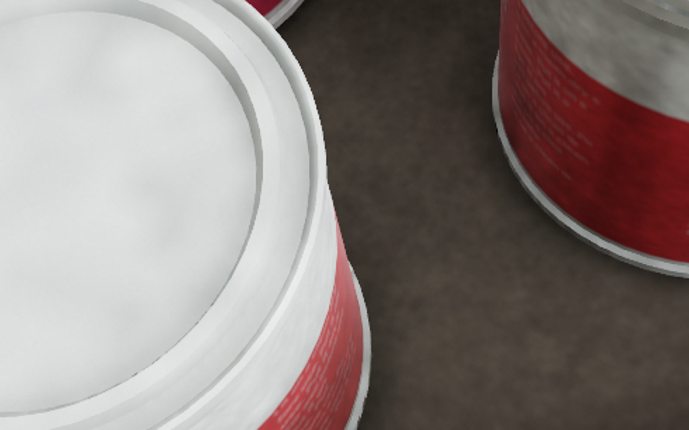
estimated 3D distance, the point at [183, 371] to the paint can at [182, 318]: 10 mm
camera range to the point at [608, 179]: 259 mm
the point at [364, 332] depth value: 280 mm
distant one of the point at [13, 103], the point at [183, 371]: The point at [13, 103]
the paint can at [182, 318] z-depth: 184 mm
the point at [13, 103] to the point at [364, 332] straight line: 115 mm
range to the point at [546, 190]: 290 mm
